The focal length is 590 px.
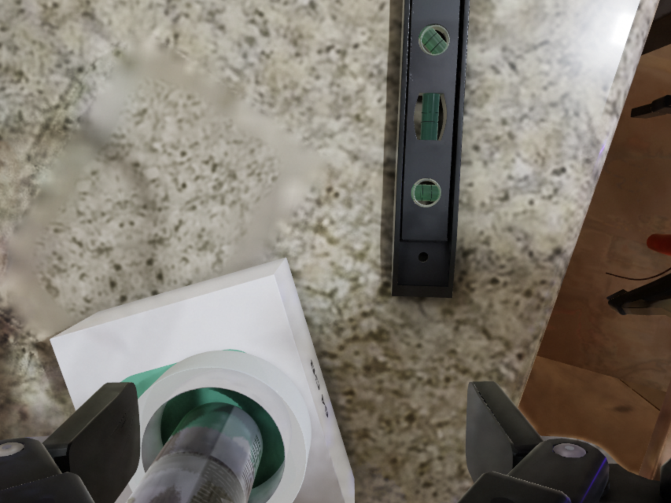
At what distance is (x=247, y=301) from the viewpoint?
0.332 meters

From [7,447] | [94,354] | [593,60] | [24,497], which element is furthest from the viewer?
[593,60]

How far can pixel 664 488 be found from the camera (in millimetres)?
93

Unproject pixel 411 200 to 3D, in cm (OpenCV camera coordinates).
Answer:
(4.8, -3.2, 37.4)

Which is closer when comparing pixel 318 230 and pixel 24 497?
pixel 24 497

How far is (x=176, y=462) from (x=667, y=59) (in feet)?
4.166

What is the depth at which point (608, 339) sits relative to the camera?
4.163 feet

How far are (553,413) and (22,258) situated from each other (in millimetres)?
711

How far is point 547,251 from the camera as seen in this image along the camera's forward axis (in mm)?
391

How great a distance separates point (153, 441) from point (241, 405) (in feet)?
0.169

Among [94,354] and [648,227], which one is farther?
[648,227]

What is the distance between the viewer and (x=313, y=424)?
34.1 cm

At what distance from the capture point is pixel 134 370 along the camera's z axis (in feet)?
1.111

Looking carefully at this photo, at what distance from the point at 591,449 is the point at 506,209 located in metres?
0.304

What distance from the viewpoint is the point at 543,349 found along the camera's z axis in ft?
4.183

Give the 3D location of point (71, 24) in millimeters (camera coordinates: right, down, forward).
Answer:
(-169, -145, 378)

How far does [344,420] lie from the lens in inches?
16.16
